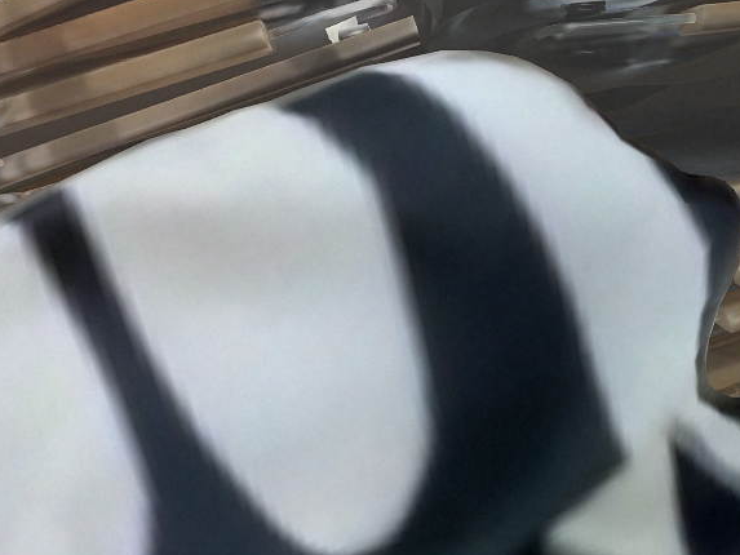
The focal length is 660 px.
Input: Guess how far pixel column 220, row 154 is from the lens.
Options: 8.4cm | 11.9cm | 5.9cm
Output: 11.9cm
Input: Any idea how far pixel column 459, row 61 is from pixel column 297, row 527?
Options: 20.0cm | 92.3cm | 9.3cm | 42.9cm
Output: 9.3cm
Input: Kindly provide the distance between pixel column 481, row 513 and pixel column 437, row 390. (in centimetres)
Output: 2.7cm
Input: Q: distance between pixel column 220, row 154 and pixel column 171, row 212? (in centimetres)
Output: 1.4cm
